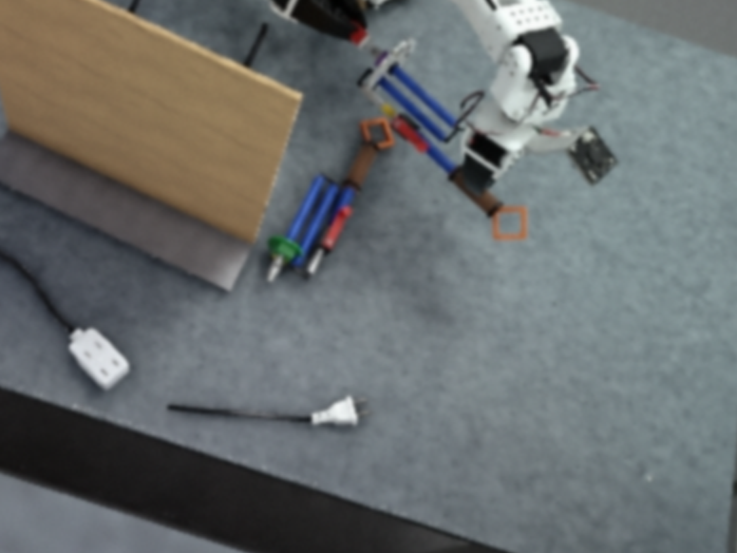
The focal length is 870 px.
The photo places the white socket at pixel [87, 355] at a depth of 740 mm.
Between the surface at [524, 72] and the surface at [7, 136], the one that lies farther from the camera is the surface at [7, 136].
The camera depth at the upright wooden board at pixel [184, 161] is 728 mm.
